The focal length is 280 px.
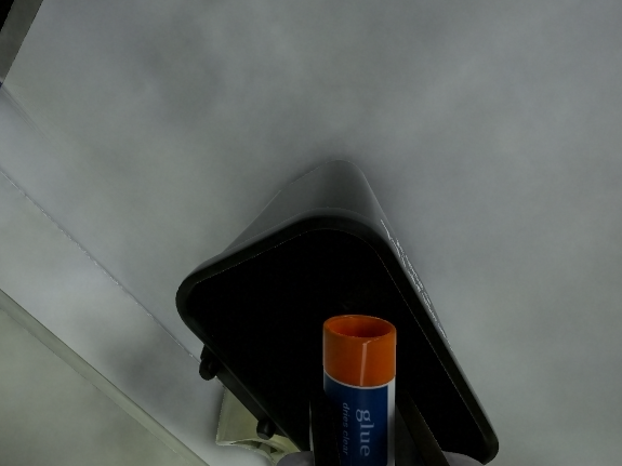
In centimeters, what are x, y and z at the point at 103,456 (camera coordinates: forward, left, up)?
(32.7, 25.0, -26.9)

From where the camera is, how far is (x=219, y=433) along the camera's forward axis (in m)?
0.400

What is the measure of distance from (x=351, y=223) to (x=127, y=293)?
42.2 cm

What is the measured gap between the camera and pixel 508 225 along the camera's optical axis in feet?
0.885

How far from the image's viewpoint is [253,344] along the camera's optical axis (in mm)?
193

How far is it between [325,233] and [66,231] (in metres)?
0.363

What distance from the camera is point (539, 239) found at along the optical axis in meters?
0.271

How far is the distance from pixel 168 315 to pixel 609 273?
519 millimetres

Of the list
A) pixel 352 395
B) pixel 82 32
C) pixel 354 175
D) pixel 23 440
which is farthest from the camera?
pixel 23 440

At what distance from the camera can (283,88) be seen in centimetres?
24.9

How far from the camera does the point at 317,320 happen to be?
0.280 metres

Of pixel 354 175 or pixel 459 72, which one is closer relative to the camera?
pixel 354 175

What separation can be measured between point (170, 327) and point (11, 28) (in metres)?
0.393

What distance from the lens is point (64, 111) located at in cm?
29.5

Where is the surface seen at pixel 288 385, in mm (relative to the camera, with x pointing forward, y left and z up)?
(207, 17, -112)

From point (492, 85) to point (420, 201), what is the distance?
10.4cm

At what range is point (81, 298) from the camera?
0.356 meters

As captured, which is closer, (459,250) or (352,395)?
(352,395)

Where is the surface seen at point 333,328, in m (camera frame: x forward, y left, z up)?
(0.117, -0.009, -0.039)

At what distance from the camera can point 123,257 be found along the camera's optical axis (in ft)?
1.241

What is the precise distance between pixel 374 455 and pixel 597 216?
288 millimetres

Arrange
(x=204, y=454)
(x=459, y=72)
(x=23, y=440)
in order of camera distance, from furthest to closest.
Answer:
(x=204, y=454) → (x=23, y=440) → (x=459, y=72)

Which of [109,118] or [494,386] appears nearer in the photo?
[109,118]
